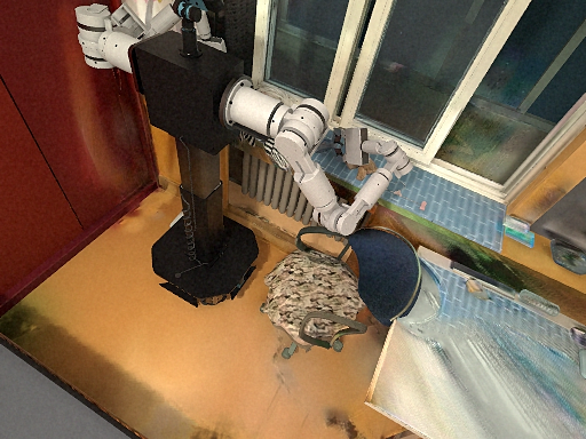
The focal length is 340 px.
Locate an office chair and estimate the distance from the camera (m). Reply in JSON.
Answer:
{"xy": [315, 282], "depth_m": 1.739}

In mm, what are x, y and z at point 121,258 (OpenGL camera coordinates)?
(-1038, -240, -2033)

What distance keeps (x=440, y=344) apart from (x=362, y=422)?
26.14 inches

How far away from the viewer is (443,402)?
119.8cm

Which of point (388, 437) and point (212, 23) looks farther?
point (212, 23)

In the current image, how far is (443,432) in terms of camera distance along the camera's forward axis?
44.75 inches

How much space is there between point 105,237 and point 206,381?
3.633 ft

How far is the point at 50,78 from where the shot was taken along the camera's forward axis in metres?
1.454

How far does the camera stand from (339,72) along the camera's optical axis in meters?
1.618

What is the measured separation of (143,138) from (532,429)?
236.6 centimetres

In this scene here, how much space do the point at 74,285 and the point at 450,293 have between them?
1.971m

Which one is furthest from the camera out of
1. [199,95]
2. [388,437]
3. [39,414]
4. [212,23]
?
[212,23]

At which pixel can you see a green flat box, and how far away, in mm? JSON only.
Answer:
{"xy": [519, 236], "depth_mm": 1516}

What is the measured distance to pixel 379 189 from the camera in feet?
3.921

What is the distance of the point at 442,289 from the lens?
4.930ft

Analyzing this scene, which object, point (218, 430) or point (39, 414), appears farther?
point (218, 430)

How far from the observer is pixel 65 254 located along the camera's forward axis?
1930 mm

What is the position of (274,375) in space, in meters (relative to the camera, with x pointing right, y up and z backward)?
(-0.099, -0.816, -1.751)

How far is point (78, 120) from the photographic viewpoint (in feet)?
5.474
